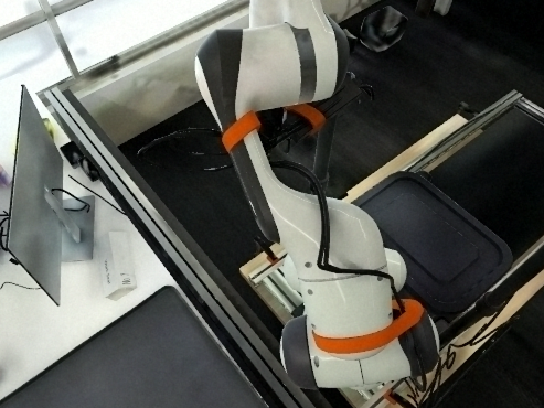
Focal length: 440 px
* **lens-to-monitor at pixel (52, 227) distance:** 1.20 m
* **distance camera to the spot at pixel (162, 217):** 1.68 m
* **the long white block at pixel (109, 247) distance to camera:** 1.37 m
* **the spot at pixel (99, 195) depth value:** 1.51 m
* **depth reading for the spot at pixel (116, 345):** 1.22 m
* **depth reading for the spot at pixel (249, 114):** 0.51 m
